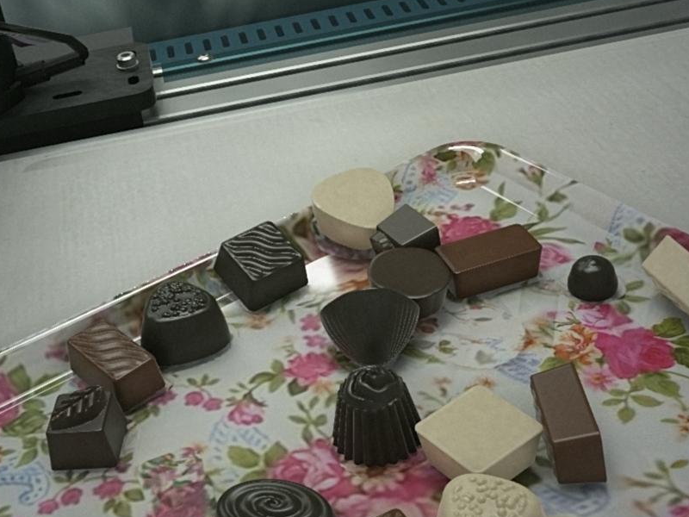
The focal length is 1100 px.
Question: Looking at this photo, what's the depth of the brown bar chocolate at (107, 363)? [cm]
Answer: 37 cm.

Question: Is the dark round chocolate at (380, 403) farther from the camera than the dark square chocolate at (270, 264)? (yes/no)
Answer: No.

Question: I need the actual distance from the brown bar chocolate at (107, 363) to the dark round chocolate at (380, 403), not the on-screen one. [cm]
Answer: 10 cm.

